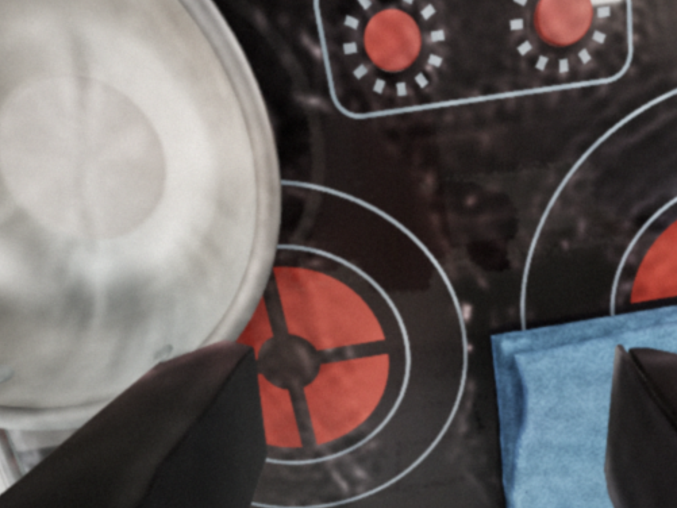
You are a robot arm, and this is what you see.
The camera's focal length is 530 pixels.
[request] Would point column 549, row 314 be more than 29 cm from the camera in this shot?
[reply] No.
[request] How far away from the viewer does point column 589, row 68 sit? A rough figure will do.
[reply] Around 11 cm.
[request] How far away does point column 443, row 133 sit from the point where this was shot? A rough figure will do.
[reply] Maybe 12 cm.
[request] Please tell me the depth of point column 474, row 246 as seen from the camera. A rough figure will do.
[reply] 13 cm.
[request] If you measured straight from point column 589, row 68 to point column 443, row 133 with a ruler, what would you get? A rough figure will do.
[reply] Close to 4 cm.
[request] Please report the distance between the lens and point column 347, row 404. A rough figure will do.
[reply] Somewhere near 14 cm.
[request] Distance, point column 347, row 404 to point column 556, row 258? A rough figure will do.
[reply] Looks like 7 cm.
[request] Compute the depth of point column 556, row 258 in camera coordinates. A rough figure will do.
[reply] About 12 cm.
